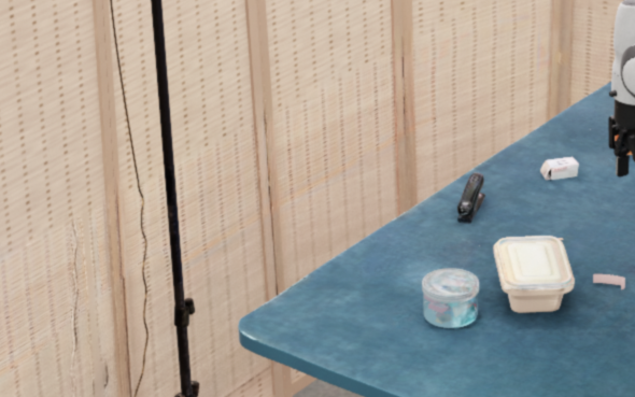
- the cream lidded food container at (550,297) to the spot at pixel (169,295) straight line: 3.1 ft
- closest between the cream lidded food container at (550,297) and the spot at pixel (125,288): the cream lidded food container at (550,297)
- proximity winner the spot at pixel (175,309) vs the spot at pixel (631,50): the spot at pixel (631,50)
